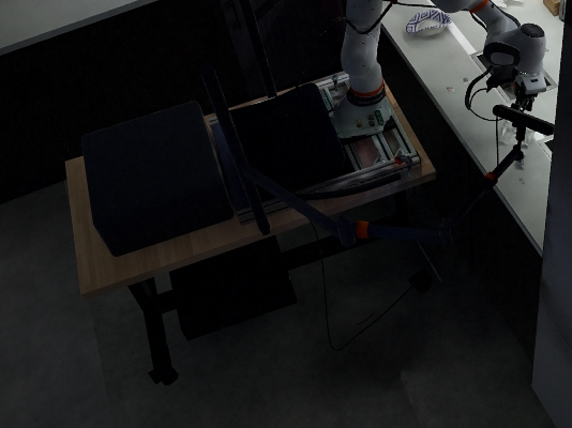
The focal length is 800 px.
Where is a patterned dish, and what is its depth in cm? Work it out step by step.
Location: (431, 21)
Endpoints: (406, 30), (448, 16)
Apparent span = √((448 − 406)² + (30 − 16)²) = 44 px
True span ≈ 17.0 cm
Depth = focal length × true span / apparent span = 800 × 17.0 / 44 = 309.1 cm
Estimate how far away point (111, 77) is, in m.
3.614
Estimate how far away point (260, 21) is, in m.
3.703
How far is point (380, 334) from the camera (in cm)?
318.4
